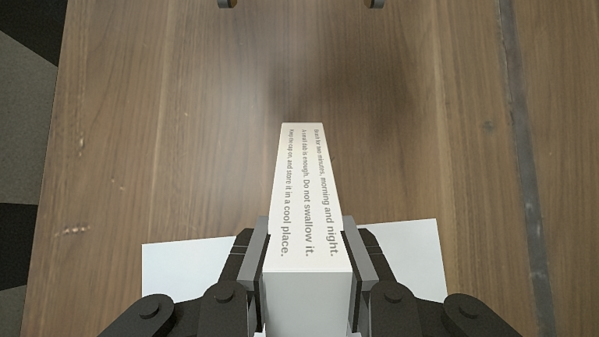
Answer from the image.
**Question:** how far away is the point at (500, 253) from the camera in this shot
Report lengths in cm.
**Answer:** 30.5 centimetres

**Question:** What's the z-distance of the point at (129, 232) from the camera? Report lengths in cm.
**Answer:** 30.6 centimetres

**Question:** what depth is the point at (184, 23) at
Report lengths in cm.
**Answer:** 34.1 centimetres

